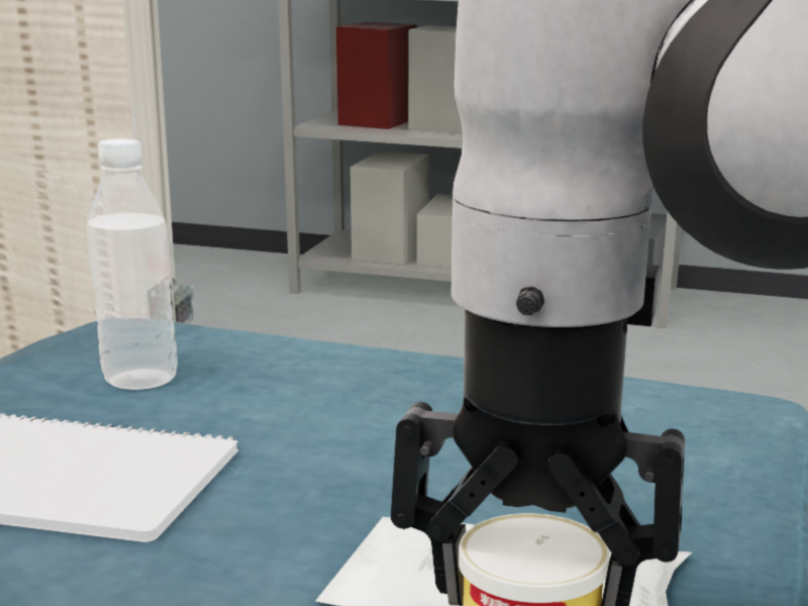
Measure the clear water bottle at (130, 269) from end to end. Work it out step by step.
Actual span ≈ 18.4 cm
Edges: (121, 167), (141, 388)
Span in pixels = √((141 − 121)² + (388 − 167)²) = 222 px
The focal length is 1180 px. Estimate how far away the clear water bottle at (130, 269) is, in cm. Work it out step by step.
Depth = focal length × actual span / span in pixels = 1180 × 18.4 / 222 = 97.8 cm
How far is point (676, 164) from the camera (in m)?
0.40
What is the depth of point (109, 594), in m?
0.70
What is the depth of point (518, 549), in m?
0.58
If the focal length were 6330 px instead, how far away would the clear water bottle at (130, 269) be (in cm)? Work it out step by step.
Depth = focal length × actual span / span in pixels = 6330 × 18.4 / 222 = 524.6 cm
